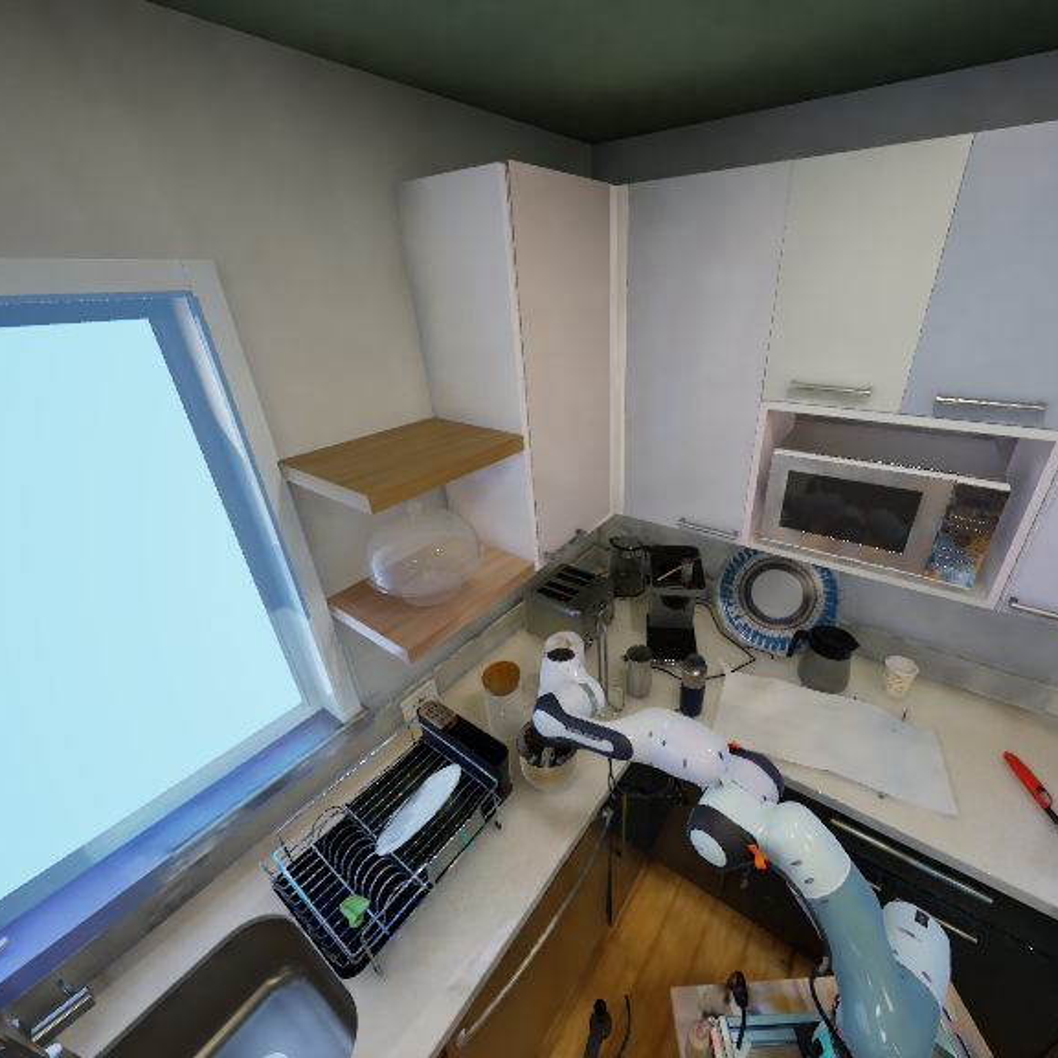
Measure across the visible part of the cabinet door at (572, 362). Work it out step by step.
Real size ≈ 91.3 cm
Edges: (555, 171), (589, 534)
Apparent size = √((589 − 555)² + (534 − 171)²) = 365 px
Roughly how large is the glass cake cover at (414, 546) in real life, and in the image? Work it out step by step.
Real size ≈ 24.6 cm
Edges: (365, 546), (478, 546)
Apparent size = 478 − 365 = 113 px
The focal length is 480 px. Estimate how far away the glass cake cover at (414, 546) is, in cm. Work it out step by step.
Distance from the camera = focal length × real size / apparent size = 480 × 24.6 / 113 = 104.5 cm
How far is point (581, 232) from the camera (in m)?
1.136
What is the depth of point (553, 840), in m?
1.164
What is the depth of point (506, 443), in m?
1.095
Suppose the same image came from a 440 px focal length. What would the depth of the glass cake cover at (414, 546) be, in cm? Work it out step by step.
Distance from the camera = focal length × real size / apparent size = 440 × 24.6 / 113 = 95.8 cm
